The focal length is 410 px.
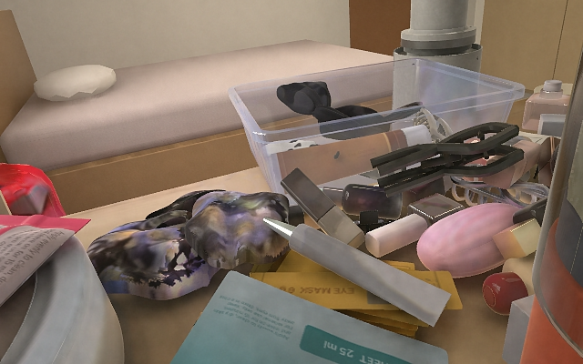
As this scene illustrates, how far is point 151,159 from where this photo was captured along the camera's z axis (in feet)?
5.98

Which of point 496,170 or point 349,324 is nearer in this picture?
point 349,324

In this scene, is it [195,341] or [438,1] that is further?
[438,1]

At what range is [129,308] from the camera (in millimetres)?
267

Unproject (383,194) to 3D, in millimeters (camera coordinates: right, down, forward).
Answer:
(72, 10, 320)

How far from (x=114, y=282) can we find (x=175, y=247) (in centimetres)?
4.3

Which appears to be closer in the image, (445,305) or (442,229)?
(445,305)

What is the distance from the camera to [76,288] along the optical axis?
0.20 metres

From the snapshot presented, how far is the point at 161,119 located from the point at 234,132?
1.123ft

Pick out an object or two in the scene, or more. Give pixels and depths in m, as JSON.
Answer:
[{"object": "grey tube", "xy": [359, 272], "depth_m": 0.230}]

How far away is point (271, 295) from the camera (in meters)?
0.22

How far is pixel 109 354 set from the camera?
0.676ft

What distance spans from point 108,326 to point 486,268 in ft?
0.72

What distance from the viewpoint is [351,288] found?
23.5 cm

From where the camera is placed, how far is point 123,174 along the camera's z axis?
70.80 inches

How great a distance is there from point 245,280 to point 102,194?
1.76 m

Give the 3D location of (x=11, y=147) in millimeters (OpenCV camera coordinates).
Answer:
(-1105, -135, 1610)

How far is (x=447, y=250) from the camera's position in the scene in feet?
0.81
